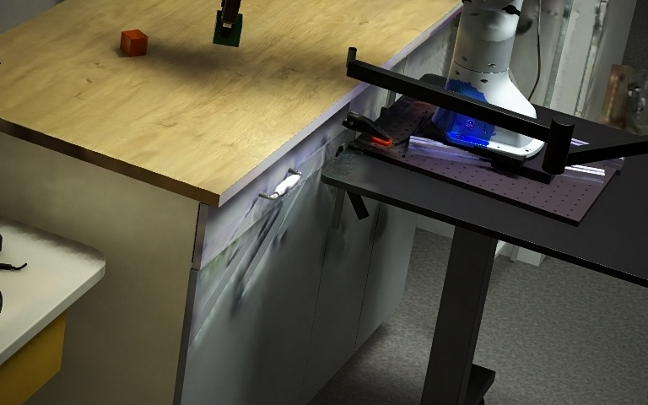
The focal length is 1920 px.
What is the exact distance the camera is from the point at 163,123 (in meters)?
3.50

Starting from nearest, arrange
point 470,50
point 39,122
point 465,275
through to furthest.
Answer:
point 39,122
point 470,50
point 465,275

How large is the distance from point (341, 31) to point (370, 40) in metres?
0.07

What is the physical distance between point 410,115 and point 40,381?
1.00 meters

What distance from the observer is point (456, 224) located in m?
3.53

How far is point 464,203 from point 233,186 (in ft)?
1.62

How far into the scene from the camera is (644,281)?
3.43 metres

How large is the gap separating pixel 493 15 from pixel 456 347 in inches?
28.61

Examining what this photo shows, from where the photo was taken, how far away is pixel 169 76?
12.099 feet

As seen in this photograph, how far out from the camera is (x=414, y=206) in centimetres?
355.3

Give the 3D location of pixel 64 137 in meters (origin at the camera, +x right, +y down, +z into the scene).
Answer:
(-0.460, -0.116, 3.394)

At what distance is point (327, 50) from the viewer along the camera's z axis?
154.10 inches

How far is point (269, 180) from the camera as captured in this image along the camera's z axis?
355.3 centimetres

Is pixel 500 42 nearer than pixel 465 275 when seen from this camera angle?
Yes

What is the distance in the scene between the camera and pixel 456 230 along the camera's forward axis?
385.7 cm

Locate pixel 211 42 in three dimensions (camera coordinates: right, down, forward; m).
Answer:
(-0.227, -0.322, 3.862)

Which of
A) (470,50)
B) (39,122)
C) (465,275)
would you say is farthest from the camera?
(465,275)

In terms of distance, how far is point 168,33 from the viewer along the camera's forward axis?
12.705ft

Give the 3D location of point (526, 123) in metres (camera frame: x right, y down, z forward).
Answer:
(0.328, -0.128, 3.097)

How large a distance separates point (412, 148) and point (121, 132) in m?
0.60

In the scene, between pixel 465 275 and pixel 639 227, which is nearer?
pixel 639 227

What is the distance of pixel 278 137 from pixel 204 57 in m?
0.36
